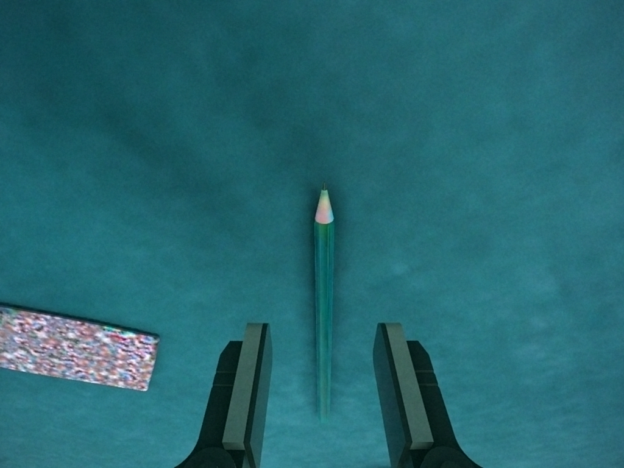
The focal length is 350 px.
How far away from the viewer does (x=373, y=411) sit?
0.753ft

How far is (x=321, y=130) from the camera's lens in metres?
0.12

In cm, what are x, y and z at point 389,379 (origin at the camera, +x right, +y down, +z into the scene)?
(2.2, 4.1, 9.9)

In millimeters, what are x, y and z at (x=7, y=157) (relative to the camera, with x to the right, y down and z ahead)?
(-106, -27, 123)

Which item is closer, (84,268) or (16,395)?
(84,268)

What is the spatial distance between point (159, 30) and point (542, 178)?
13.4cm

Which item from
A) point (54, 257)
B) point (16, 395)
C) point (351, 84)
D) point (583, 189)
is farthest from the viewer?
point (16, 395)

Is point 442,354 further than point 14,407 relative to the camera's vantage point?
No

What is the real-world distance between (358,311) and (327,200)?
6.8 centimetres

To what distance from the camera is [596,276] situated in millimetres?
156

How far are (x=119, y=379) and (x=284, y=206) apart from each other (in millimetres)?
155

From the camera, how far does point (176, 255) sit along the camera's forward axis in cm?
15.0

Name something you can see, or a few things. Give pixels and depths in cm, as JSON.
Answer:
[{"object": "pencil", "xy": [326, 251], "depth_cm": 13.9}, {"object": "pink patterned rectangle", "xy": [66, 356], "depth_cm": 19.1}]

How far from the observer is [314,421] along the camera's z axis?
0.24m

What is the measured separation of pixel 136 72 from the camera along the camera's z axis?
106mm

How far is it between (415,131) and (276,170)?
0.05 meters

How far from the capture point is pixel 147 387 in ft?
0.69

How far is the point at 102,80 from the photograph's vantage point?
10.8 cm
